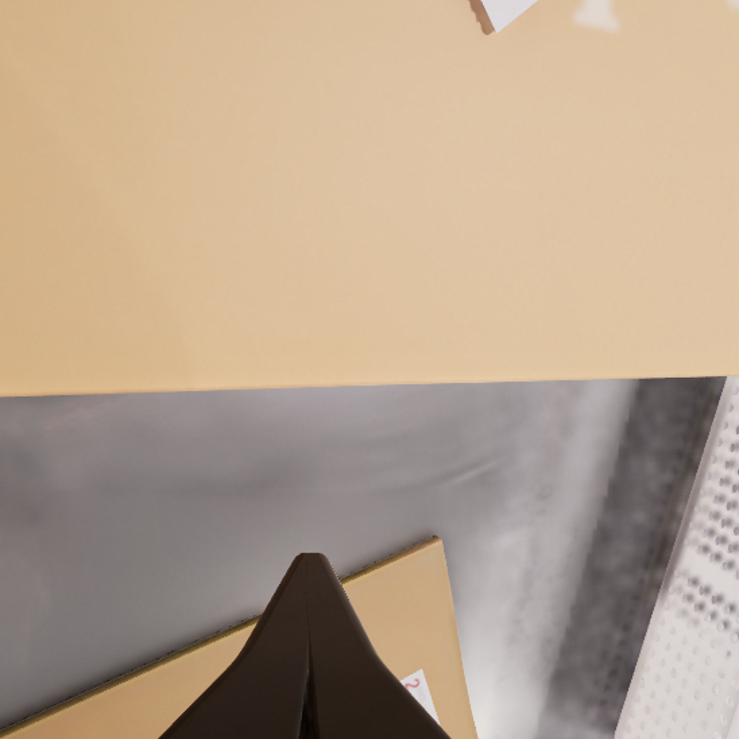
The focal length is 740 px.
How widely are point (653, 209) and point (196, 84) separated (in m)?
0.097

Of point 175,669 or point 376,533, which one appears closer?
point 175,669

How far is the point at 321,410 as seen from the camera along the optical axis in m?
0.400

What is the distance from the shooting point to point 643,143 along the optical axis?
0.499 feet

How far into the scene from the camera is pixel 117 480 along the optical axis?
36.2cm

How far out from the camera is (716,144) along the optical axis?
16.1cm

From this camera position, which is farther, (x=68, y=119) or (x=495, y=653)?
(x=495, y=653)

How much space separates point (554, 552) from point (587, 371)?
362 millimetres

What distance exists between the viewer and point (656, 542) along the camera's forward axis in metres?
0.529

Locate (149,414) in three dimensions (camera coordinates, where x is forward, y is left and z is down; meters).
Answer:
(0.361, 0.111, 0.023)

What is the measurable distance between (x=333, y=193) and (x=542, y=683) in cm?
47.8

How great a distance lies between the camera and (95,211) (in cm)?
10.8

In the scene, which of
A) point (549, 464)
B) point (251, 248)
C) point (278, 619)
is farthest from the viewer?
point (549, 464)

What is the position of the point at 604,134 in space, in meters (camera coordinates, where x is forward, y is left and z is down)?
(0.147, -0.046, -0.046)

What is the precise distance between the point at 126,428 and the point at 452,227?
0.872 feet

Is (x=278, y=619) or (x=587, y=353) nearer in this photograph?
(x=278, y=619)

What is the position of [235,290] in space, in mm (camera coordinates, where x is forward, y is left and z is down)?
(121, 22, -13)

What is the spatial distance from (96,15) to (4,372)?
0.176ft

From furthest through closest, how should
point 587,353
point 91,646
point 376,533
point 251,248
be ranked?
point 376,533, point 91,646, point 587,353, point 251,248

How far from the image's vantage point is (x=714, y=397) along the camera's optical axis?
1.704 feet

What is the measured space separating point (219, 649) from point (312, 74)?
35.1 centimetres

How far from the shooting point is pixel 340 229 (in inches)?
5.00

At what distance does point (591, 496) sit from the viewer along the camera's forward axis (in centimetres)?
49.5
